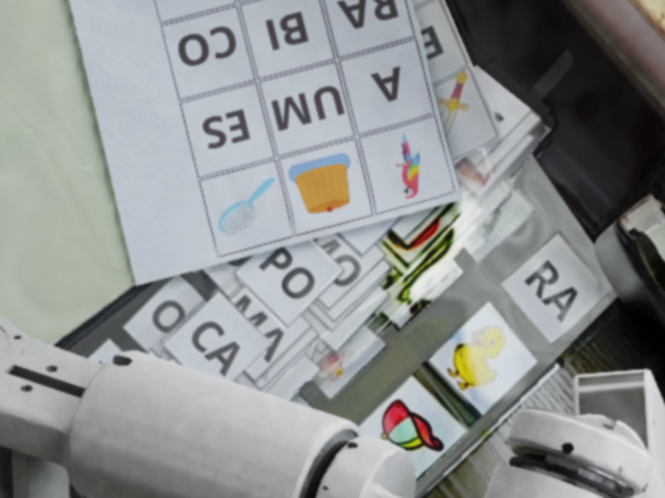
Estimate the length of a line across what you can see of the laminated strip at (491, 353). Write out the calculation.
Real span: about 9.3 cm
Edge pixels: (427, 287), (531, 394)
Span in pixels = sqrt((531 - 427)^2 + (394 - 287)^2) = 149 px
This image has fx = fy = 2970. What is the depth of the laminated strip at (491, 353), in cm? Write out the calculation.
Distance from the camera = focal length * real span / span in pixels = 2970 * 9.3 / 149 = 185.4 cm
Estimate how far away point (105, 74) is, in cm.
186.5
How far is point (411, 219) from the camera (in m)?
1.843
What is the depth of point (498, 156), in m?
1.843
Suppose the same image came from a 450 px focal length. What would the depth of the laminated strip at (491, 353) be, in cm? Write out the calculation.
Distance from the camera = focal length * real span / span in pixels = 450 * 9.3 / 149 = 28.1 cm
